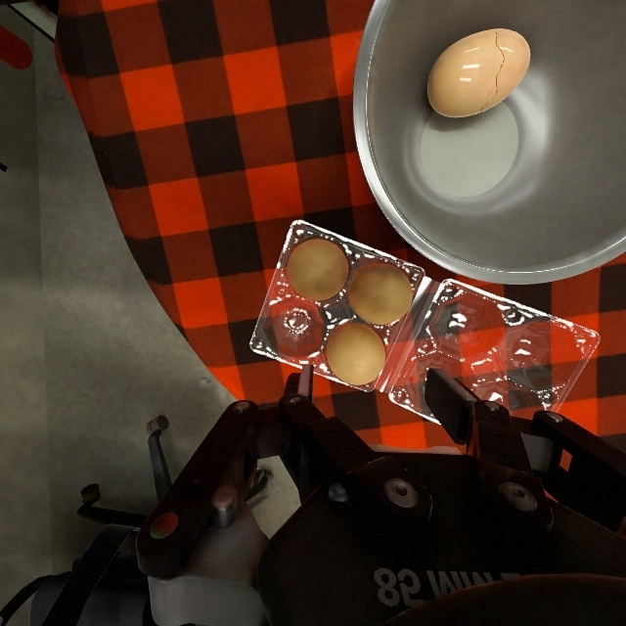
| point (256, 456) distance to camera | 105 millimeters |
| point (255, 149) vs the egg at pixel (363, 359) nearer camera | the egg at pixel (363, 359) |
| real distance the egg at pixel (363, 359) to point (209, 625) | 142 millimeters |
